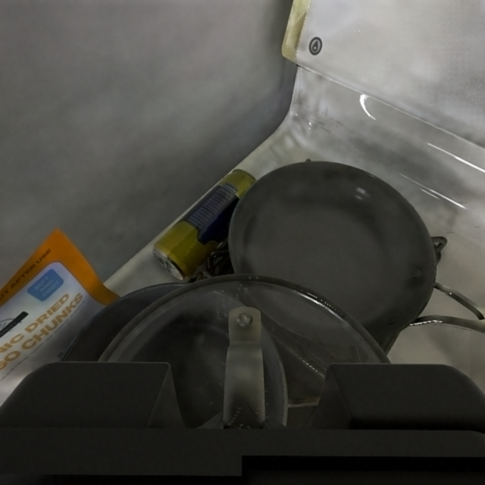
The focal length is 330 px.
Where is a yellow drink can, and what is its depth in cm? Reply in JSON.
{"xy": [187, 233], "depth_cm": 36.7}
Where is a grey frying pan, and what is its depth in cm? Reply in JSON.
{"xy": [380, 230], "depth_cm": 37.7}
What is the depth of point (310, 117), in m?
0.495
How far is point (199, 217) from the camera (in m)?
0.376
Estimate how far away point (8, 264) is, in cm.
30.7
